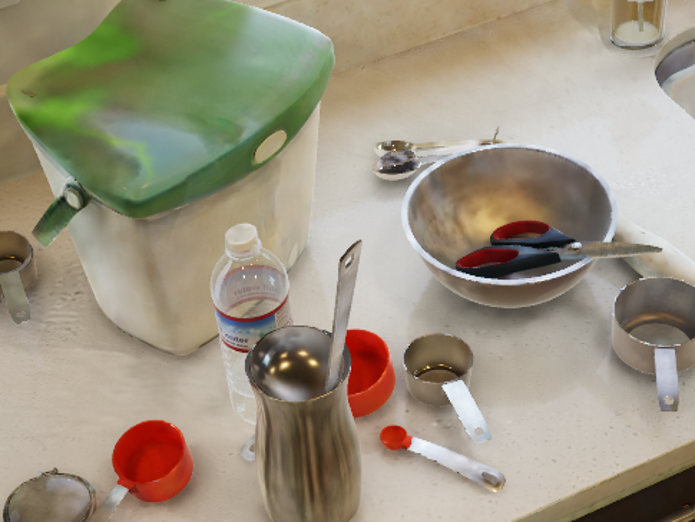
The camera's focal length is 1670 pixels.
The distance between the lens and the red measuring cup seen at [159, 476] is 1.4 m.
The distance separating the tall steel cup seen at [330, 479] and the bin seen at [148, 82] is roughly 0.4 m.
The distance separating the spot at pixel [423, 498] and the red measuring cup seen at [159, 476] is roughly 0.2 m.
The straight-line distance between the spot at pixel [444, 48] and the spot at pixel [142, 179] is 0.6 m.
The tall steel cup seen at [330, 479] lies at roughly 1.3 m from the camera.
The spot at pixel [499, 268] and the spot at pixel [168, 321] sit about 0.3 m from each other.
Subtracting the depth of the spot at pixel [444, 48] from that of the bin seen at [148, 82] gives -0.4 m.
